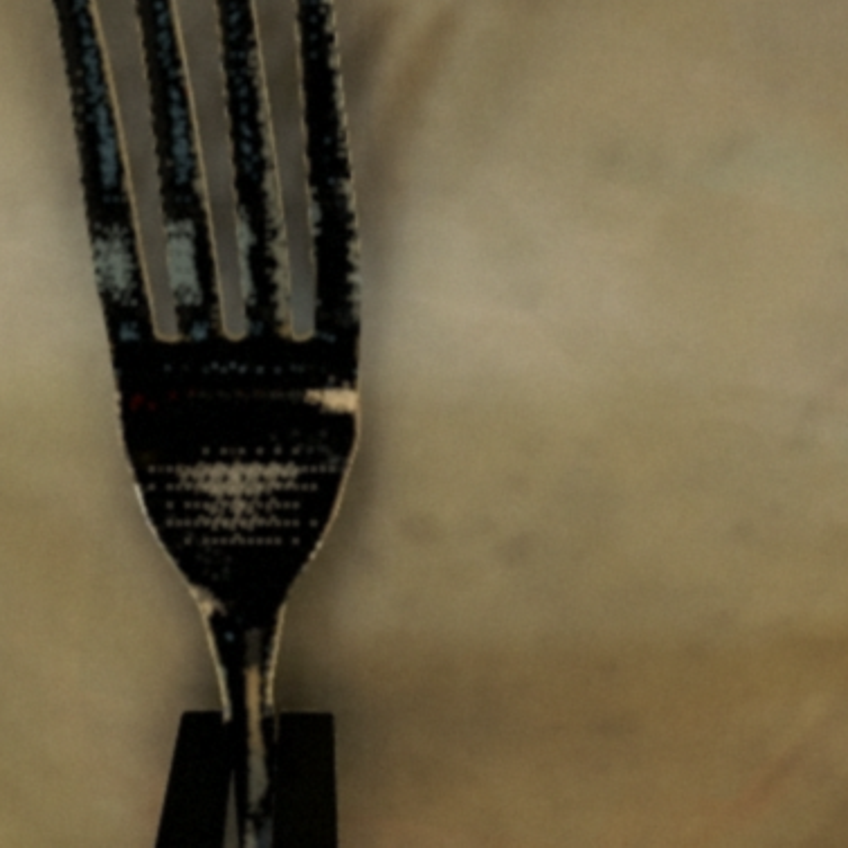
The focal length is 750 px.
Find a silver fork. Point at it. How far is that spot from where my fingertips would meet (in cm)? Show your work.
Where the fingertips would meet: pixel (261, 762), depth ≈ 9.9 cm
Silver fork: pixel (214, 491), depth ≈ 8.0 cm
Ahead = object depth - fingertip depth = 8.0 - 9.9 = -1.9 cm
Right of the fingertips ≈ -0.4 cm
Down from the fingertips ≈ -3.8 cm
Straight-line distance = √(ahead² + right² + down²) = √((-1.9)² + (-0.4)² + (-3.8)²) = 4.3 cm
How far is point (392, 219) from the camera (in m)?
0.072
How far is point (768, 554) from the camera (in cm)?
9.1
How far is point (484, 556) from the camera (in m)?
0.091
